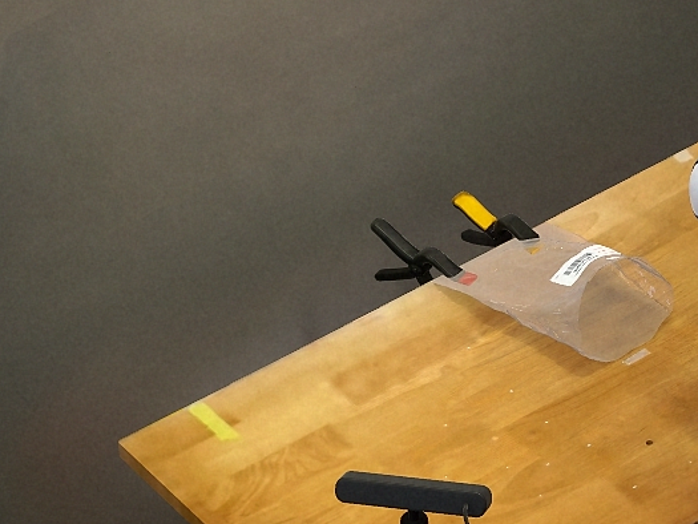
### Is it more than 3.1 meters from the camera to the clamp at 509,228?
Yes.

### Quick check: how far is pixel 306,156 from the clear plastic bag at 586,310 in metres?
0.50 meters.

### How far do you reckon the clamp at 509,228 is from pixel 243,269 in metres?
0.41 meters.

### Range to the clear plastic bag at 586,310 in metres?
4.49 meters.

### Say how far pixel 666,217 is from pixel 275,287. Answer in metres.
0.59 meters.

